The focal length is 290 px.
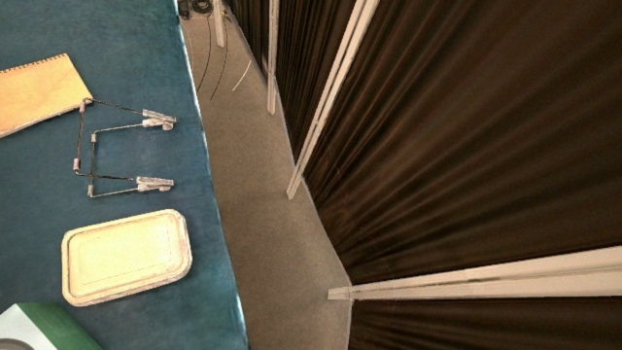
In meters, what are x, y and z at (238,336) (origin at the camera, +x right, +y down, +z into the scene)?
(-0.126, 0.282, 0.507)

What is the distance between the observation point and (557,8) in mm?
271

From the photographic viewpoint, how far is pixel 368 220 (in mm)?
735

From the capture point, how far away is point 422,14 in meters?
0.409

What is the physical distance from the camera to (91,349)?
441mm

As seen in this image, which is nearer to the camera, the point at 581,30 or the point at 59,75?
the point at 581,30

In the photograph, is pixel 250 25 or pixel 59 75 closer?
pixel 59 75

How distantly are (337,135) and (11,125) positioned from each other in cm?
67.8

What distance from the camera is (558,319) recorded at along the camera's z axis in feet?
1.131

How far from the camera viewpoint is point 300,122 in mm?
1010

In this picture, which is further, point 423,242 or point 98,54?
point 98,54

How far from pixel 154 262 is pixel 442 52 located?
54.0 cm

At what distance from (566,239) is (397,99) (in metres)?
0.301

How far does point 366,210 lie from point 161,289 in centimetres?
46.9

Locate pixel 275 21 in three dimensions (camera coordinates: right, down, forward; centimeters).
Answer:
(-12.5, -53.8, 102.6)

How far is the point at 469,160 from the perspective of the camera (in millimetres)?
413

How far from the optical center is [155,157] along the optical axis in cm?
60.9

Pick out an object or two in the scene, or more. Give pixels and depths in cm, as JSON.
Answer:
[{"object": "silver wire laptop stand", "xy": [156, 117], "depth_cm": 59.3}]
